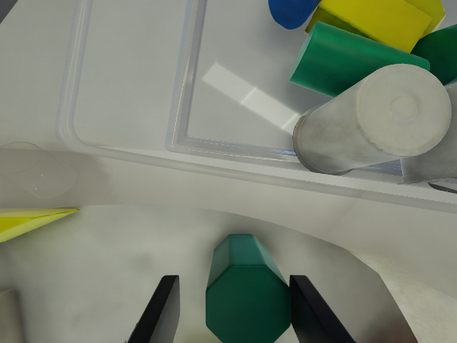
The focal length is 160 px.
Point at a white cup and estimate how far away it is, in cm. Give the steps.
Pixel: (415, 120)
Opposite edges: (360, 80), (381, 162)
Size in pixels = sqrt((381 - 360)**2 + (162 - 80)**2) = 85 px
Physical size ~ 3.6 cm
Depth = focal length * physical size / size in pixels = 160 * 3.6 / 85 = 6.8 cm
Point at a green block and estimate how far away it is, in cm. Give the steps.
Pixel: (259, 309)
Opposite edges: (205, 292), (290, 292)
Size in pixels = 290 - 205 = 85 px
Physical size ~ 3.8 cm
Depth = focal length * physical size / size in pixels = 160 * 3.8 / 85 = 7.2 cm
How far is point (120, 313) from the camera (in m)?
0.112
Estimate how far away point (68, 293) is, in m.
0.113
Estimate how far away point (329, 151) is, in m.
0.082
